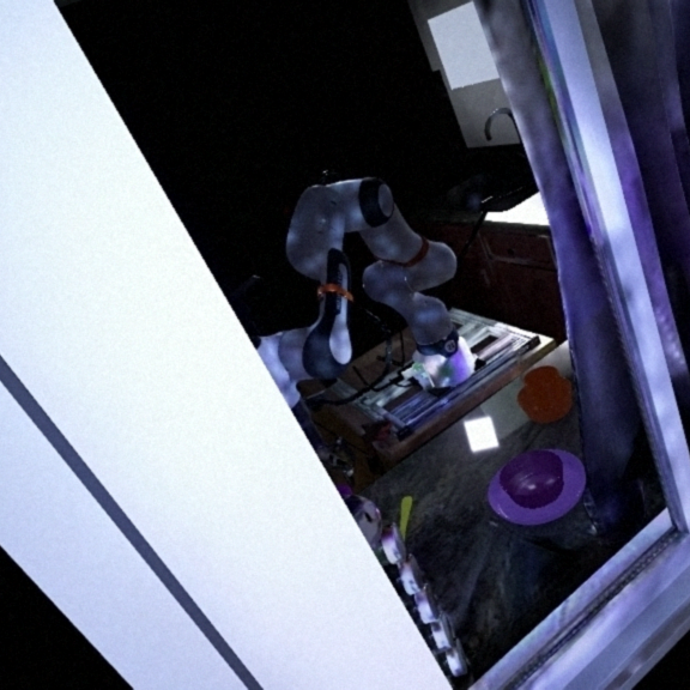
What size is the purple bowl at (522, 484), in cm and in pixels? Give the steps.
Actual size ≈ 12.0 cm
Opposite edges: (499, 479), (562, 479)
Size in the image = 562 - 499 = 63 px
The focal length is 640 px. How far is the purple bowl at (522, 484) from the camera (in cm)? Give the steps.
Depth = focal length × actual size / size in the image = 640 × 12.0 / 63 = 121.9 cm
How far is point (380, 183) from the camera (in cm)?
136.1
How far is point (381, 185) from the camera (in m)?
1.366
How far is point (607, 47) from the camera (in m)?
0.798
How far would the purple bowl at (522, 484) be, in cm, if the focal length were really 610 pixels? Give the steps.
Depth = focal length × actual size / size in the image = 610 × 12.0 / 63 = 116.2 cm
